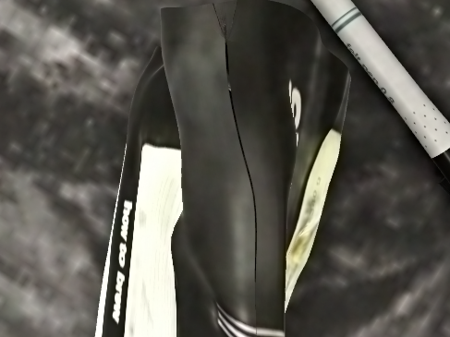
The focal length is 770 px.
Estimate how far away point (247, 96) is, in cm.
13.5
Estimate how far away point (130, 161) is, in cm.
24.1
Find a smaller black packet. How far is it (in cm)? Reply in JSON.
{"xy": [204, 201], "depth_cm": 14.4}
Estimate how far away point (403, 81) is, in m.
0.26
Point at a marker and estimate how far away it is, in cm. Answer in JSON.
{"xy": [370, 43], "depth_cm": 26.3}
